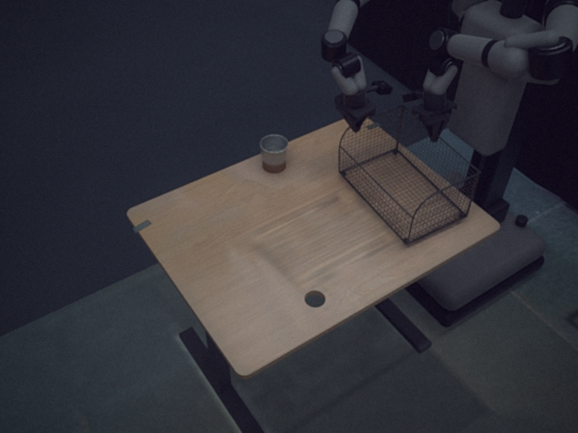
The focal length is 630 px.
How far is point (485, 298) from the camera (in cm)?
211.9
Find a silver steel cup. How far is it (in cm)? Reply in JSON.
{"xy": [272, 163], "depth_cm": 176.6}
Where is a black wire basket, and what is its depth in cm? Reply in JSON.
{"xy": [395, 152], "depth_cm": 182.7}
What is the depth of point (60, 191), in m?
2.572
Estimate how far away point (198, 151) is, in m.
2.764
